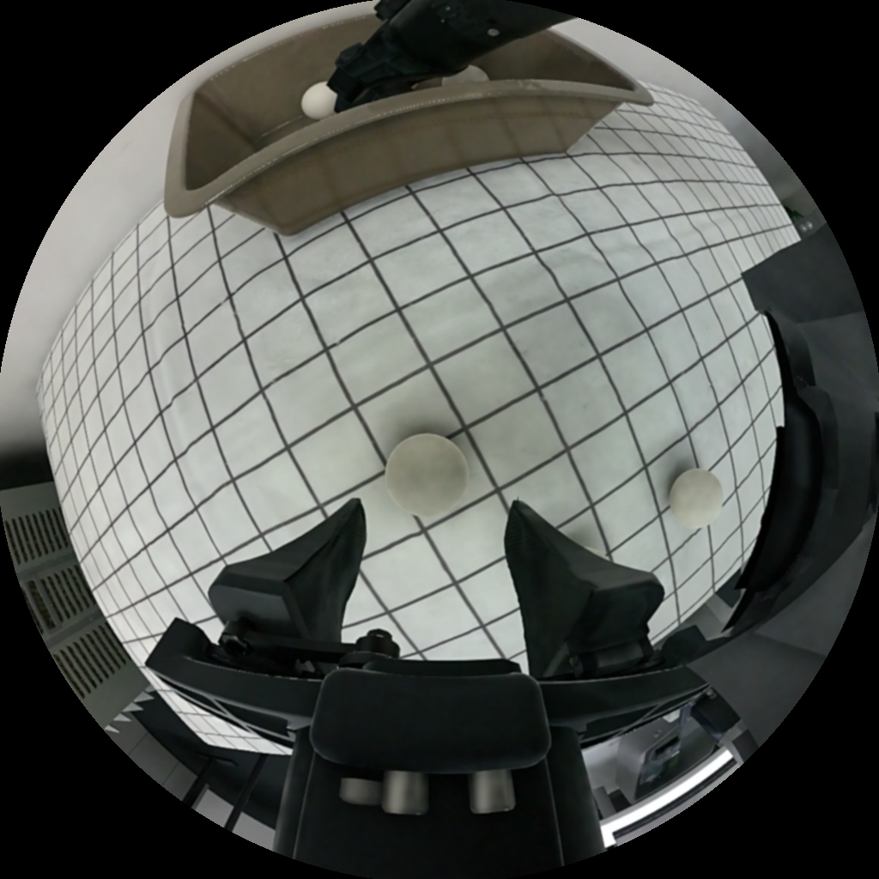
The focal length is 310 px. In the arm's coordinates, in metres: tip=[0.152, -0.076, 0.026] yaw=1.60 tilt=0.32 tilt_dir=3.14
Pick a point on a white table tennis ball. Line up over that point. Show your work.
White table tennis ball: at (424, 484)
Going straight down, the gripper lands at: (438, 509)
Error right in the picture ≈ -0.006 m
Error up in the picture ≈ 0.012 m
Picture right, in the arm's axes = (cos(yaw), sin(yaw)) = (cos(1.60), sin(1.60)) = (-0.029, 1.000)
Picture up, in the arm's axes = (-sin(yaw), cos(yaw)) = (-1.000, -0.029)
Move = error right × picture right + error up × picture up = -0.006 × (-0.029, 1.000) + 0.012 × (-1.000, -0.029) = (-0.012, -0.006) m
New position = tip + move = (0.152, -0.076) + (-0.012, -0.006) = (0.140, -0.082) m
Length of the move = √((-0.012)² + (-0.006)²) = 0.013 m
Lined up before the move (within 0.02 m)? 0.013 < 0.02, so yes
